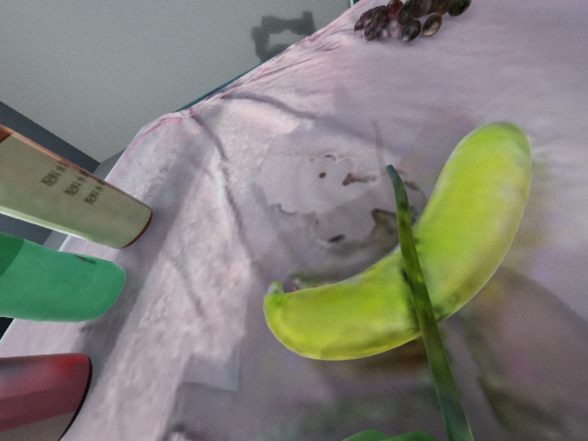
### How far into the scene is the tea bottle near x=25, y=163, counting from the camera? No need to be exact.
6 inches

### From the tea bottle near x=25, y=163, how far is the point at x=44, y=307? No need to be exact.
5 inches

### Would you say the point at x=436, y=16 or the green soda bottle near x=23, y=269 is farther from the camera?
the point at x=436, y=16

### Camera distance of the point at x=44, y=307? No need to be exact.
6 inches

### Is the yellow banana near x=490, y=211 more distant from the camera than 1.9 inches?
yep

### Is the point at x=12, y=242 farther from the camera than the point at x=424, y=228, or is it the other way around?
the point at x=12, y=242

